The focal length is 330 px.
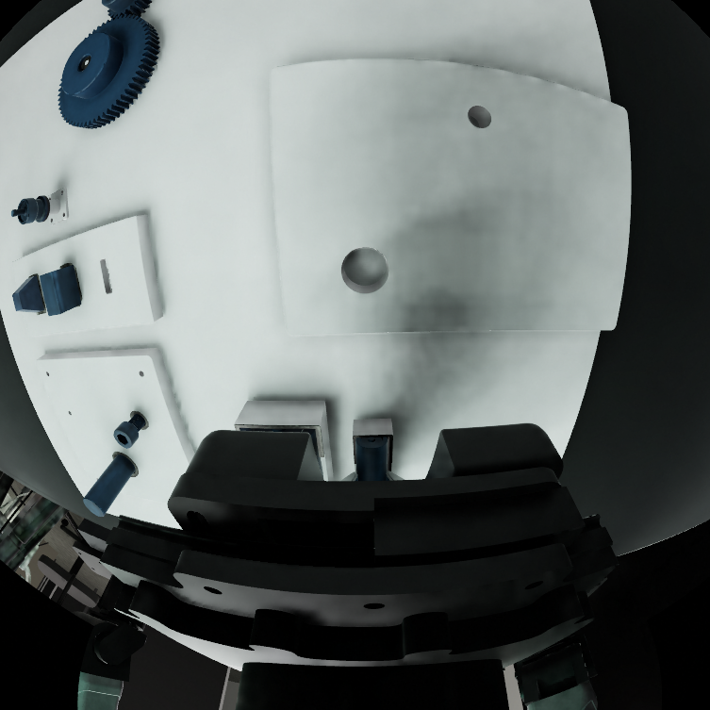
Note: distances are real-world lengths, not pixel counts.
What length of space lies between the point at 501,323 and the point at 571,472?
0.147 metres

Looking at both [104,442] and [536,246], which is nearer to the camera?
[536,246]

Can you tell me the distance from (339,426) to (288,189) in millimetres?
111

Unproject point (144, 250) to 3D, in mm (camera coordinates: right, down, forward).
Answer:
(-93, -46, 119)

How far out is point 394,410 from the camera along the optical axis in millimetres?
156

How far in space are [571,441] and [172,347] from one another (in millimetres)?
238

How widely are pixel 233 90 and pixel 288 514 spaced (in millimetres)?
147

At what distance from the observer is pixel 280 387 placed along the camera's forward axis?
15.2 cm

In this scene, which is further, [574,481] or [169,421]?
[574,481]

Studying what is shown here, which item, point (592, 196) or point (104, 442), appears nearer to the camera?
point (592, 196)

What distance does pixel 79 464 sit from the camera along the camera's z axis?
190mm

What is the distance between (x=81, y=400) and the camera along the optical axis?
151 millimetres

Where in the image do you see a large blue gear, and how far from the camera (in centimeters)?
(95, 95), 8.2 centimeters

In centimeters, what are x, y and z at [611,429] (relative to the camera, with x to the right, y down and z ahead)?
(17.3, 5.0, 16.9)

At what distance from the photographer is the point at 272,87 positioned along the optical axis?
87 mm

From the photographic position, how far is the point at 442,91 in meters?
0.087

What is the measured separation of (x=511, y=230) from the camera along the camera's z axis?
0.107 m

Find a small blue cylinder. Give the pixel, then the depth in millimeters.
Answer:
(125, 435), 135 millimeters

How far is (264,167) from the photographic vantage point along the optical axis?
112mm
